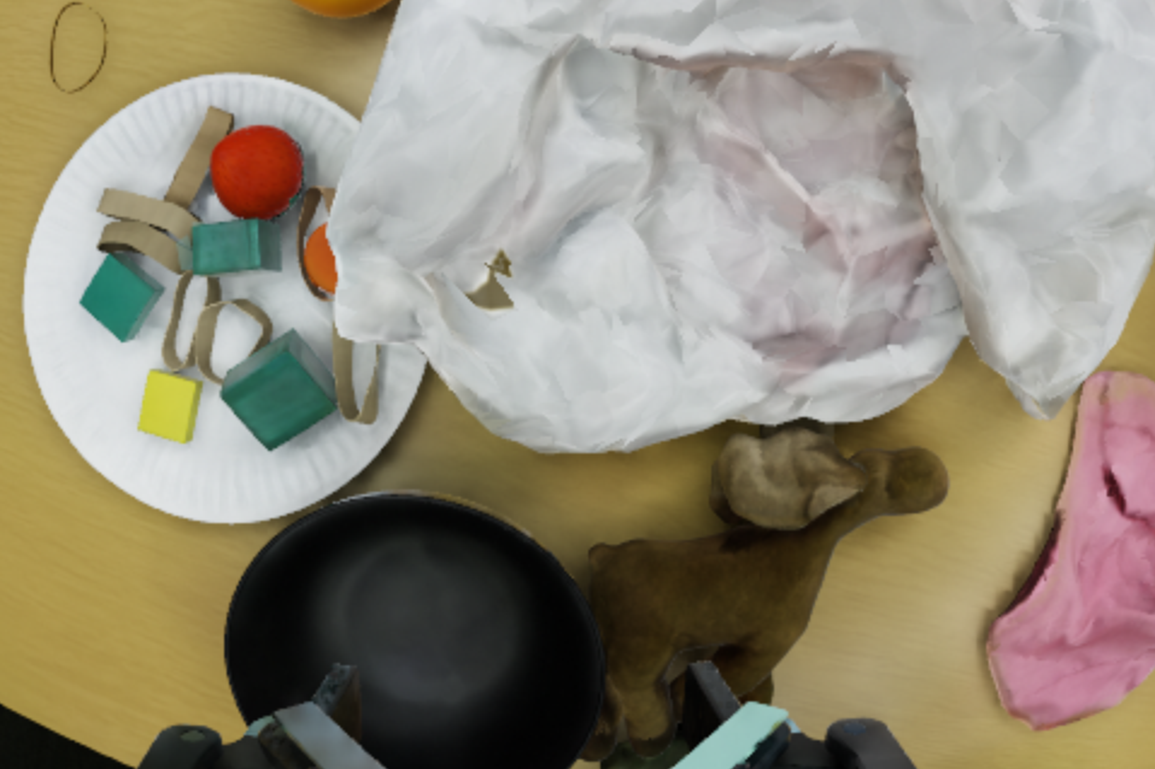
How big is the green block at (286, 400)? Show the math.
Real size ~ 4.2 cm
Opposite edges: (255, 354), (306, 430)
Size in the image = sqrt((306 - 255)**2 + (430 - 354)**2) = 92 px
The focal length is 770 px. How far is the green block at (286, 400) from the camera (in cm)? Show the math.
Depth = focal length * real size / size in the image = 770 * 4.2 / 92 = 35.2 cm
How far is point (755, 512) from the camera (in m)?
0.33
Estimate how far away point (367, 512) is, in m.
0.35
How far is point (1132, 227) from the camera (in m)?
0.27
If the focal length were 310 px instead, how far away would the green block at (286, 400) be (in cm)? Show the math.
Depth = focal length * real size / size in the image = 310 * 4.2 / 92 = 14.2 cm
